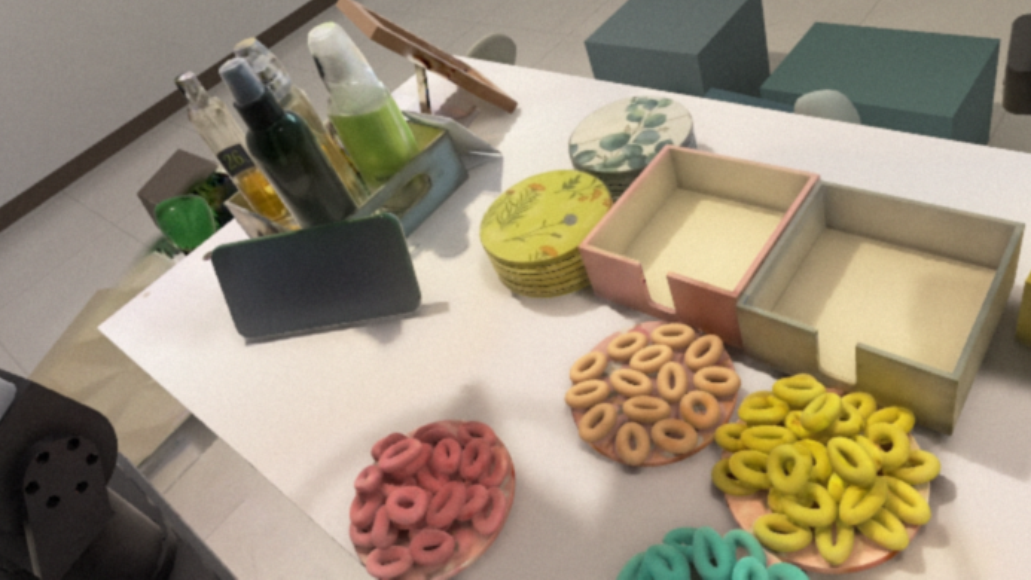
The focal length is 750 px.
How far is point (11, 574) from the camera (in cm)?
38.1
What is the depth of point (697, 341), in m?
0.46
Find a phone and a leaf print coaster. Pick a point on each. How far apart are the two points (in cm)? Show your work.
Phone: at (302, 290), depth ≈ 57.1 cm
Leaf print coaster: at (638, 133), depth ≈ 59.1 cm
Difference across the image ≈ 28.6 cm
Depth difference = 59.1 - 57.1 = 2.0 cm
Straight-line distance = √(difference across the image² + depth difference²) = √(28.6² + 2.0²) = 28.7 cm
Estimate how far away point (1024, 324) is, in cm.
40.2
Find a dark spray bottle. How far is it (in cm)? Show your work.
Location: (271, 125)
Opposite edges: (253, 160), (309, 125)
Size in pixels = √((309 - 253)² + (160 - 125)²) = 66 px
True size ≈ 4.7 cm
Depth = focal length × true size / size in pixels = 750 × 4.7 / 66 = 53.4 cm
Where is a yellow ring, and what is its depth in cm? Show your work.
Location: (814, 412)
Opposite edges: (804, 429), (839, 395)
Size in pixels = √((839 - 804)² + (429 - 395)²) = 49 px
True size ≈ 2.5 cm
Depth = focal length × true size / size in pixels = 750 × 2.5 / 49 = 38.3 cm
